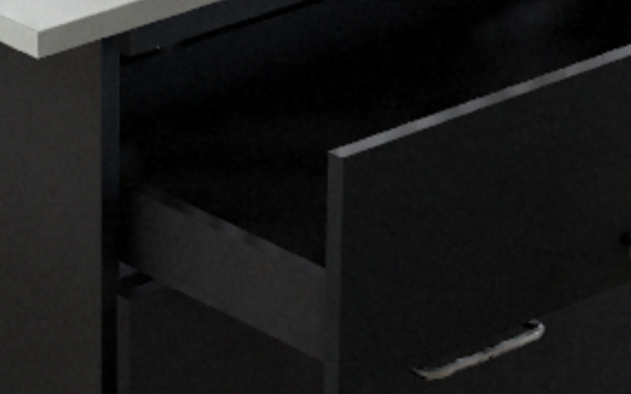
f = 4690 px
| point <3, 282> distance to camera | 364 cm |
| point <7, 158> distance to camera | 359 cm |
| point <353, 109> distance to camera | 381 cm |
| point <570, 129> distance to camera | 347 cm |
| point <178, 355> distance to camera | 360 cm |
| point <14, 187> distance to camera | 359 cm |
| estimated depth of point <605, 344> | 395 cm |
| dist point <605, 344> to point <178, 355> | 50 cm |
